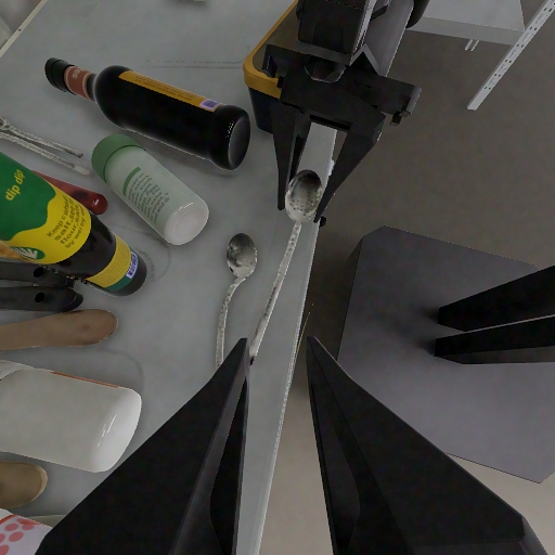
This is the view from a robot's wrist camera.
Which lies at a shorter distance from the camera: the white jar at pixel x=33, y=426 or the dark soy sauce bottle at pixel x=136, y=92? the white jar
The surface at x=229, y=394 and the steel spoon at pixel x=241, y=256: which of them is farther from the lens? the steel spoon at pixel x=241, y=256
Guess how far the surface at x=525, y=382 is from the lens. 72.7cm
